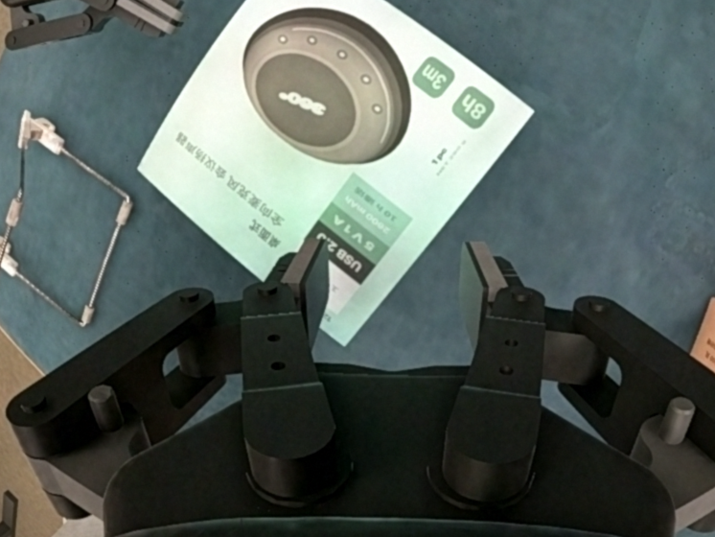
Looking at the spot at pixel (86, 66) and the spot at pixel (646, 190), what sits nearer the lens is the spot at pixel (646, 190).
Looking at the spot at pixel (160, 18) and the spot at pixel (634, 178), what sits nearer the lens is the spot at pixel (160, 18).
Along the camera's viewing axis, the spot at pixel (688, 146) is two hundred eighty-seven millimetres out.
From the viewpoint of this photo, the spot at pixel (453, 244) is three hundred thirty-seven millimetres away.
